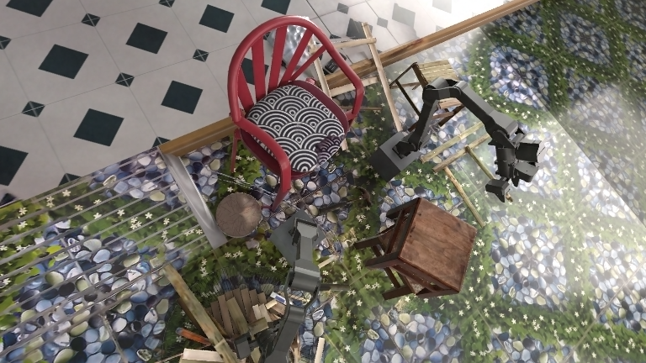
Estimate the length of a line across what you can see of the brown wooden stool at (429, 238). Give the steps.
Real size ~ 26.2 cm
Edge pixels: (408, 278), (446, 210)
Size in pixels = sqrt((446 - 408)**2 + (278 - 210)**2) = 78 px
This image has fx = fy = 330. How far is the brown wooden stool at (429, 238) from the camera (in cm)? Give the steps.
Depth = focal length * real size / size in pixels = 330 * 26.2 / 78 = 110.8 cm
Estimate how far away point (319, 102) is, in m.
1.162
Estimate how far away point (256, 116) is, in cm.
108.1
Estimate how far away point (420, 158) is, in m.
1.602
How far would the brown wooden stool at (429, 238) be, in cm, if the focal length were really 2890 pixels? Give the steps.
Depth = focal length * real size / size in pixels = 2890 * 26.2 / 78 = 970.7 cm
